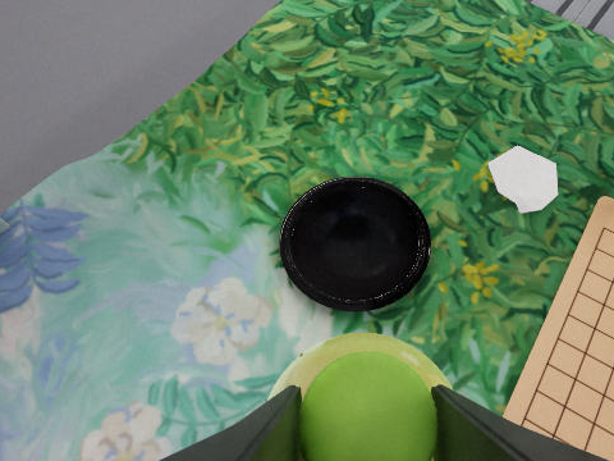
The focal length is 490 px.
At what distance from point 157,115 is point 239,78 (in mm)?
93

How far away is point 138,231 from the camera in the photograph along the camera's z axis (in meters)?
0.451

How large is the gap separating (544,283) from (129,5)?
70.66 inches

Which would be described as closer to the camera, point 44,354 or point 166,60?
point 44,354

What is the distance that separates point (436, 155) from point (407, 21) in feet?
0.636

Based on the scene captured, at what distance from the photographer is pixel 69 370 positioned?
391 millimetres

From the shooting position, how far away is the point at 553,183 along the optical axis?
44.7 centimetres

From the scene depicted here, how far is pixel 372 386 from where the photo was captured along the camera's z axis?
0.105 m

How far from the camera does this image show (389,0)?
0.586 meters

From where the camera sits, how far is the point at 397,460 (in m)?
0.098

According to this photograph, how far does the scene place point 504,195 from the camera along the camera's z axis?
1.457ft

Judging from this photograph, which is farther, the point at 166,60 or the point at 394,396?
the point at 166,60

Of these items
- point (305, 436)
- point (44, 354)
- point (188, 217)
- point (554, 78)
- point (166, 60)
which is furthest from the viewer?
point (166, 60)

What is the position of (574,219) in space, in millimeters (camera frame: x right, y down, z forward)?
(244, -10, 430)

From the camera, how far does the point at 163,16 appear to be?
173.8 centimetres

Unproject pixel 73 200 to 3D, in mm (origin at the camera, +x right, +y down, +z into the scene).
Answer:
(-208, -27, 459)

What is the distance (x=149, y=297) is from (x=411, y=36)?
394 millimetres
